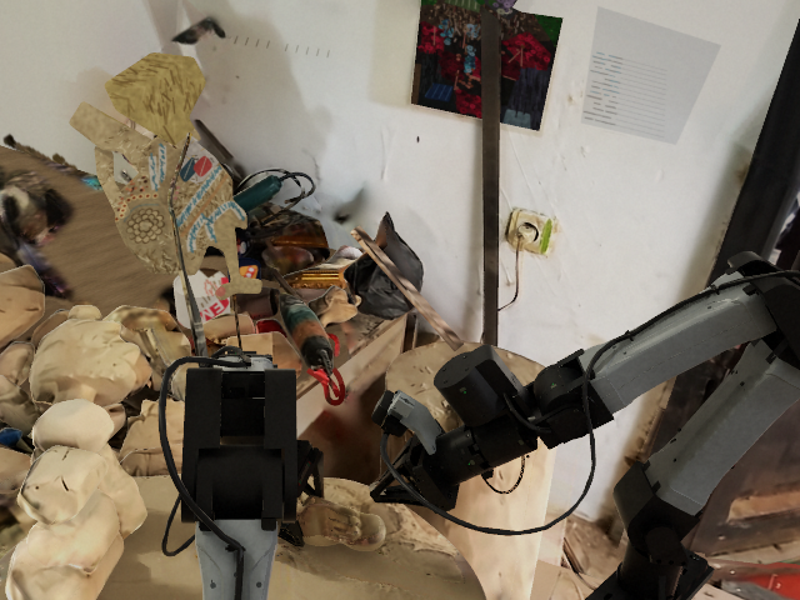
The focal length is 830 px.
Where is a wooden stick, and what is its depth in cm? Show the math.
Location: (375, 254)
Edge pixels: (353, 228), (459, 348)
Size in the image = √((459 - 353)² + (348 - 228)²) = 160 px
Actual size ≈ 30.6 cm
Distance from the camera = focal length · actual size / size in the image = 830 · 30.6 / 160 = 158.7 cm
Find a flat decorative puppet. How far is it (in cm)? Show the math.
Location: (184, 218)
Edge pixels: (121, 235), (232, 185)
Size in the image = √((232 - 121)² + (235 - 185)²) = 122 px
Actual size ≈ 16.0 cm
Distance from the camera = focal length · actual size / size in the image = 830 · 16.0 / 122 = 108.9 cm
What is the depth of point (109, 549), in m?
0.935
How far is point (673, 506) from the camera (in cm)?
89.6
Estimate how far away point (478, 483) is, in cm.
136.6
